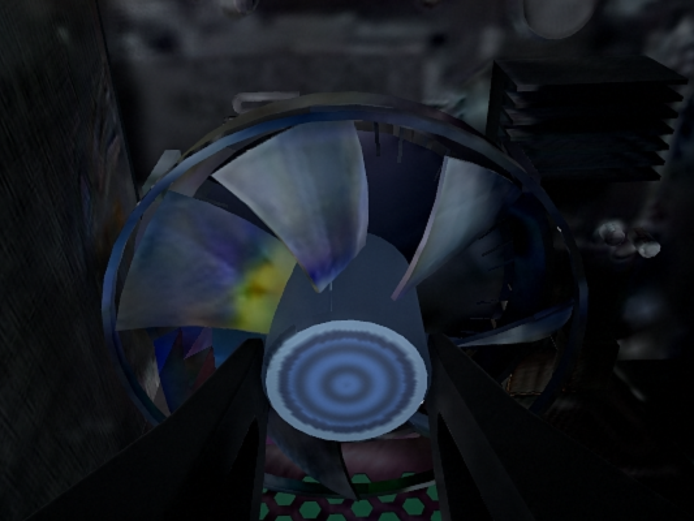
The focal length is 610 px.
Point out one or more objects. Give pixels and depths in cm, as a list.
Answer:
- blue cpu fan cooler (270, 224): 10.0 cm

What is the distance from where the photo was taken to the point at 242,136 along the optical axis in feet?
0.314

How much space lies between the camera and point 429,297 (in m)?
0.138

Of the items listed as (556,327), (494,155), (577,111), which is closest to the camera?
(494,155)

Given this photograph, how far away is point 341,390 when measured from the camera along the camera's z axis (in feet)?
0.358

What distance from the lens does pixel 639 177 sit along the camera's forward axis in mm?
156

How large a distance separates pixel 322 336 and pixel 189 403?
0.088ft

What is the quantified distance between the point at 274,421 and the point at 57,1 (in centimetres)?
10.8

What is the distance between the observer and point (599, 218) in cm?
18.9

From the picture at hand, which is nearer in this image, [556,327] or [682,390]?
[556,327]

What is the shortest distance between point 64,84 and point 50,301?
50mm

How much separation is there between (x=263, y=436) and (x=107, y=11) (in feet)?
0.369

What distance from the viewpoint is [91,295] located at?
0.499 feet

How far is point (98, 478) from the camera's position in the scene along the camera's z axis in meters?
0.065

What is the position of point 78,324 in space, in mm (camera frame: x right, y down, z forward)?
(-64, 15, 144)

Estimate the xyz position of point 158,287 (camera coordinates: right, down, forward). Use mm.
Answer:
(-35, 5, 111)

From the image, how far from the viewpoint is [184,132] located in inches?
6.64

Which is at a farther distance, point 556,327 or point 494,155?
point 556,327
